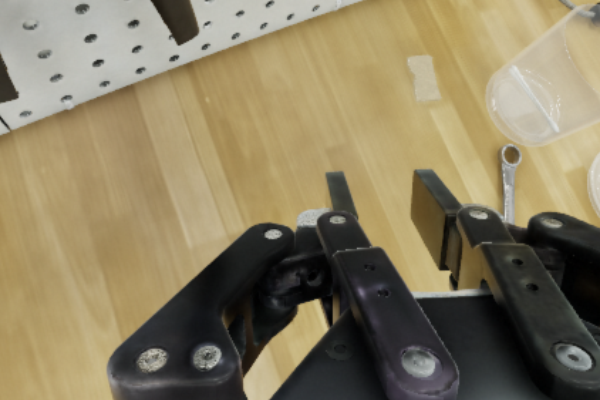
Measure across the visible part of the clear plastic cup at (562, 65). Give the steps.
Real span ≈ 8.2 cm
Edge pixels: (547, 30), (589, 126)
Apparent span = √((589 - 547)² + (126 - 30)²) = 105 px
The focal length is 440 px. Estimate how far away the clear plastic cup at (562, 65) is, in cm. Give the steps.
Depth = focal length · real span / apparent span = 440 · 8.2 / 105 = 34.4 cm
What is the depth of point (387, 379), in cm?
7.0
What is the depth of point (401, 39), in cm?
40.3
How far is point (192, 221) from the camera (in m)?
0.302
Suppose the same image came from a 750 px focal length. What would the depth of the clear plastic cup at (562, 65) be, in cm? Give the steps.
Depth = focal length · real span / apparent span = 750 · 8.2 / 105 = 58.6 cm
